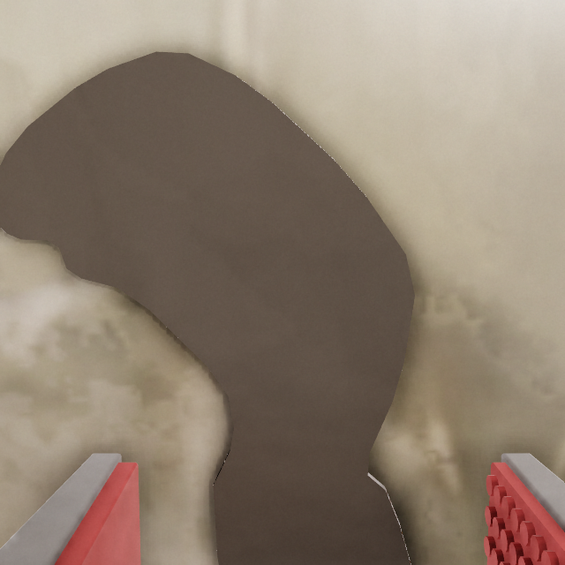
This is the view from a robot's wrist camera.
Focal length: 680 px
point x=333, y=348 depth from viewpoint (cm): 11.5
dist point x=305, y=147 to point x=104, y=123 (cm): 3.1
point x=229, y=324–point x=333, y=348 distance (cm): 1.8
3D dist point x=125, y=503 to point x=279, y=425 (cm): 3.0
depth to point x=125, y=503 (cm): 10.0
